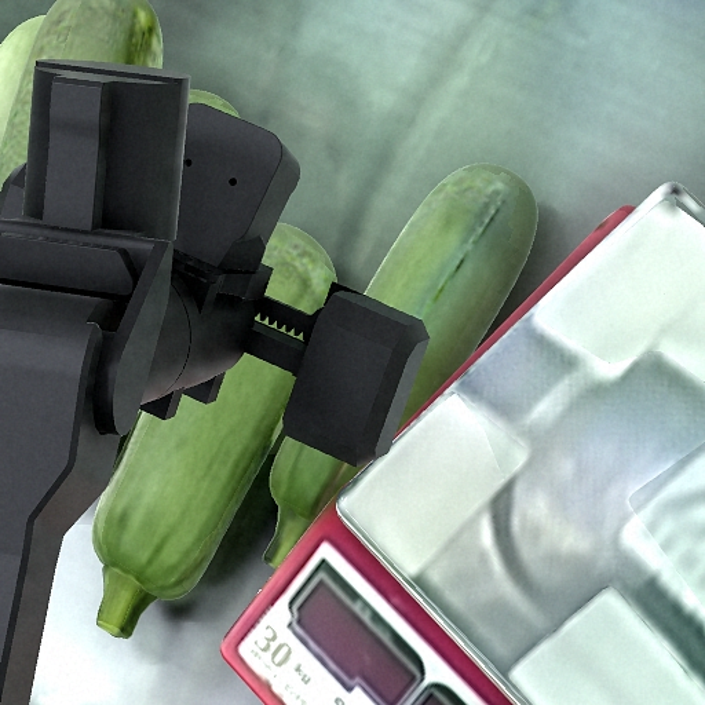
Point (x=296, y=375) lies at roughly one hundred five centimetres from the camera.
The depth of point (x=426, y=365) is one hundred twenty-seven centimetres.
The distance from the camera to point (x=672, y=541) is one hundred sixteen centimetres.
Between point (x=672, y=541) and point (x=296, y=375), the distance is twenty-one centimetres.
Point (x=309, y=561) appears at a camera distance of one hundred twenty-two centimetres.
